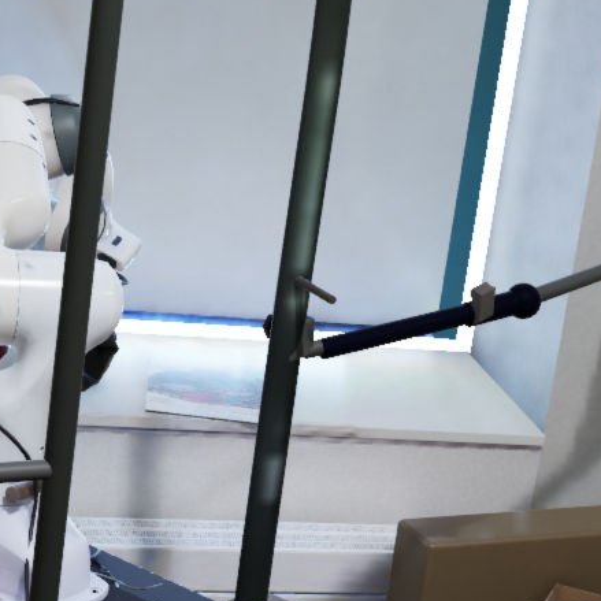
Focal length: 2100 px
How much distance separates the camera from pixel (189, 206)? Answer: 351cm
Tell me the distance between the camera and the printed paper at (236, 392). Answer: 333cm
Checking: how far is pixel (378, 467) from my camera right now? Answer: 331cm
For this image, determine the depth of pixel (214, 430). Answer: 321cm
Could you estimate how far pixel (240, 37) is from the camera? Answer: 344cm
